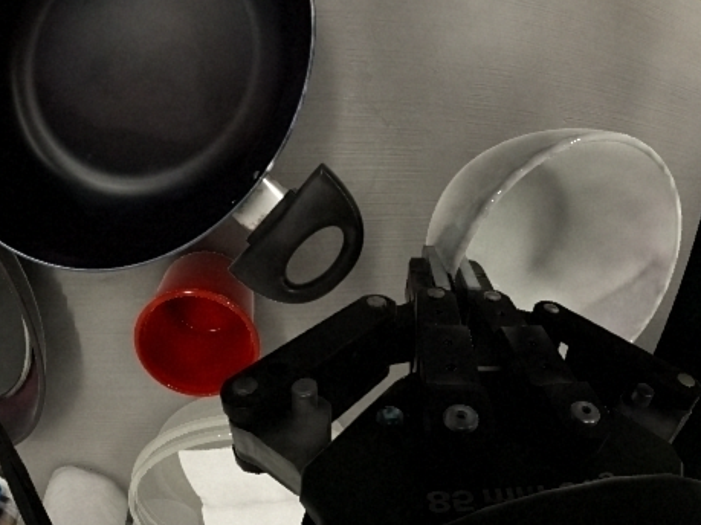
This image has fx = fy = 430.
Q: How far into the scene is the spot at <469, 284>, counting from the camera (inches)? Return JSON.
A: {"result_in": 5.3}
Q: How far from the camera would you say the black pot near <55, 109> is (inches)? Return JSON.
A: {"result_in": 10.3}
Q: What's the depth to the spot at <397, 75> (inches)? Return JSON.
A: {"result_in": 12.1}
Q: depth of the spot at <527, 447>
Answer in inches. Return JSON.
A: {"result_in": 3.0}
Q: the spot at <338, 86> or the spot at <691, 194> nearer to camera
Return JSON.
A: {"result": "spot at <338, 86>"}
